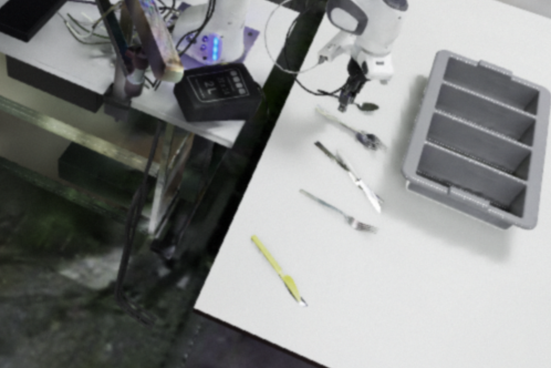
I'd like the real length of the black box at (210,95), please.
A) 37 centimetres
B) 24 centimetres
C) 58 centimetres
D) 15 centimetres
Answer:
B
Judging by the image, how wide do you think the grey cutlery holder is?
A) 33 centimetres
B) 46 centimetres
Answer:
A
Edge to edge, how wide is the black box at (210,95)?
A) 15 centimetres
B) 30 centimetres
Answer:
A
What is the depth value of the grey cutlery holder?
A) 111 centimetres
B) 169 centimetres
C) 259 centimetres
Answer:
B
